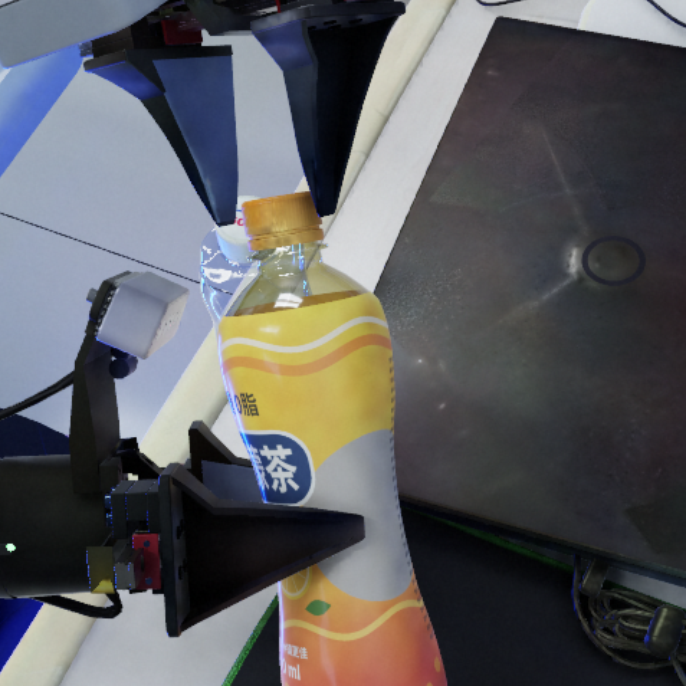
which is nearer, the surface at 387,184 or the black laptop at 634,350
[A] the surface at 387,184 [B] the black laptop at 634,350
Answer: [B]
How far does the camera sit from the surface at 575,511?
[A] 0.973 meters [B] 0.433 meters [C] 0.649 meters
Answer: [C]
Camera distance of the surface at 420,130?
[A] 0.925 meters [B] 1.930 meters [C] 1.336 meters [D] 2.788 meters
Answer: [A]
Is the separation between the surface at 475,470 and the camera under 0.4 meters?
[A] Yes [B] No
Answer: [B]
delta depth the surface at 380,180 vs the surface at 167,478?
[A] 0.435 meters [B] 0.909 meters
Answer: [A]
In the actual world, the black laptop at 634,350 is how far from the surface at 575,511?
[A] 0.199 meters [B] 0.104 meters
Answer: [B]
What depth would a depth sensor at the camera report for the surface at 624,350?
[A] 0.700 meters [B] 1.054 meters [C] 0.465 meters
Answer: [A]
